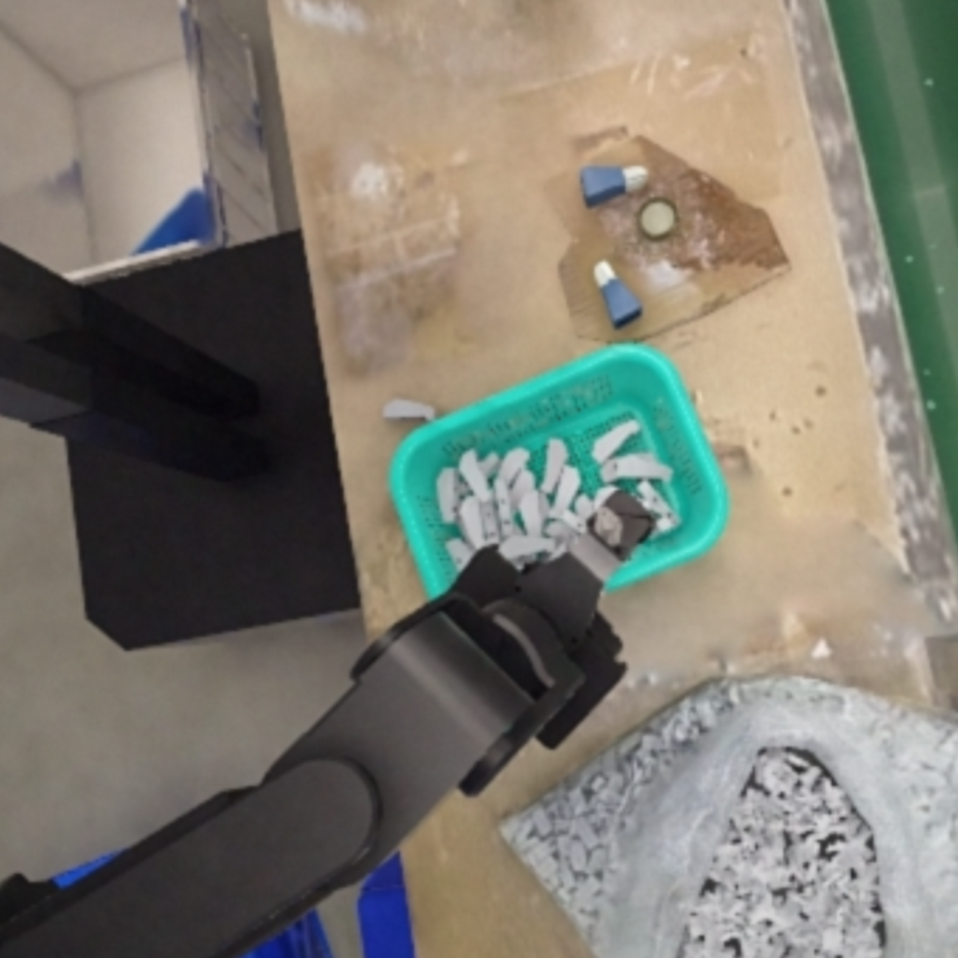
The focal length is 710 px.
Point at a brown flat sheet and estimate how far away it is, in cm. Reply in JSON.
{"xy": [703, 263], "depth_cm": 54.4}
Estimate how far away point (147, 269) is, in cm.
115.8
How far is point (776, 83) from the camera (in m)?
0.55
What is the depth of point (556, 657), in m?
0.34
